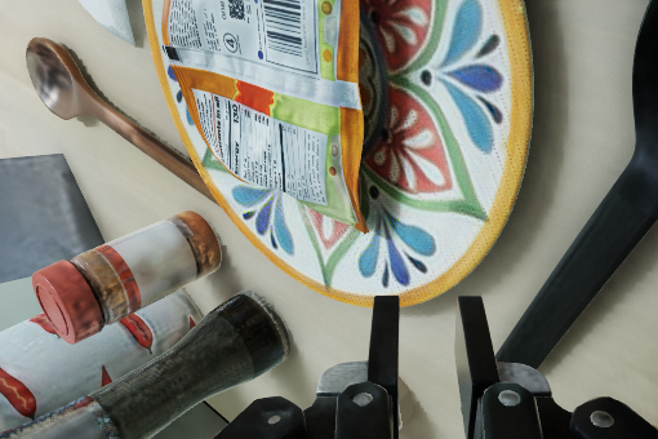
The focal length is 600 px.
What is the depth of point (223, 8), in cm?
29.2
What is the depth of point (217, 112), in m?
0.338
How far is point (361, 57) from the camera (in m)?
0.287
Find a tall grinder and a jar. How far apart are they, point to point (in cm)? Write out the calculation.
Tall grinder: at (190, 376), depth ~ 40.3 cm
Jar: at (120, 276), depth ~ 40.7 cm
Gap in the image plane ~ 8.2 cm
Depth gap = 40.7 - 40.3 = 0.4 cm
Distance = sqrt(gap in the image plane**2 + depth gap**2) = sqrt(8.2**2 + 0.4**2) = 8.2 cm
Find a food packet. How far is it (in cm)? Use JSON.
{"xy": [303, 103], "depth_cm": 28.4}
